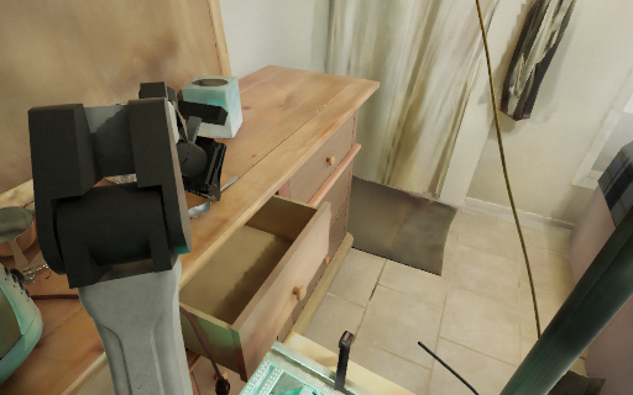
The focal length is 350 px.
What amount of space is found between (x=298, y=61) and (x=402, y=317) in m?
1.325

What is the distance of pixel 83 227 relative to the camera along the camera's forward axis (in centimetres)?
23.9

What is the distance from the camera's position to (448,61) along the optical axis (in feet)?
5.907

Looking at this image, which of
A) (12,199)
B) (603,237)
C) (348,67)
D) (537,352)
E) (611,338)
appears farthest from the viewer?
(348,67)

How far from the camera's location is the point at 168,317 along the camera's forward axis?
26.5cm

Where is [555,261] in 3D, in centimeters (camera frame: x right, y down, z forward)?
(124.6, 33.2, 184.0)

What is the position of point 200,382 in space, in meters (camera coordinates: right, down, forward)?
(-0.268, 0.428, 0.818)

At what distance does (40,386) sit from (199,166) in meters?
0.358

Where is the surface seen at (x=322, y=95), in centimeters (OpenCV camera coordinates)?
(1.9, -35.5, 122.8)

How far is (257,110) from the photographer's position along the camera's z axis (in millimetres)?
1108

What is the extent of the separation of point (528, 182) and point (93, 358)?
2.183m

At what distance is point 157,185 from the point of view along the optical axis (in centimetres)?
26.2

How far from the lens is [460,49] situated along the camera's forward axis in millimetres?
1751

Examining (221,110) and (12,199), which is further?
(12,199)

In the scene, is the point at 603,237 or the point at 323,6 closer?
the point at 603,237

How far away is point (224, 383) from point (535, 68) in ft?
5.696

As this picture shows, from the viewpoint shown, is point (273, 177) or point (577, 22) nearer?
point (273, 177)

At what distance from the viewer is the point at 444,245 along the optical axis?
74.64 inches

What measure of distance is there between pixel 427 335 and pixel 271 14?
147.7cm

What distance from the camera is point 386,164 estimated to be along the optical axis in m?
2.264

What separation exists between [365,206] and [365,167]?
0.309 m

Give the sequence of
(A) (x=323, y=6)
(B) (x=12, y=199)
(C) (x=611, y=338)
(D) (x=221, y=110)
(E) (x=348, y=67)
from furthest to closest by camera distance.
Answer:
(E) (x=348, y=67) > (A) (x=323, y=6) > (C) (x=611, y=338) > (B) (x=12, y=199) > (D) (x=221, y=110)

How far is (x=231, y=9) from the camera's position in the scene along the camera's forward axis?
1.230 meters
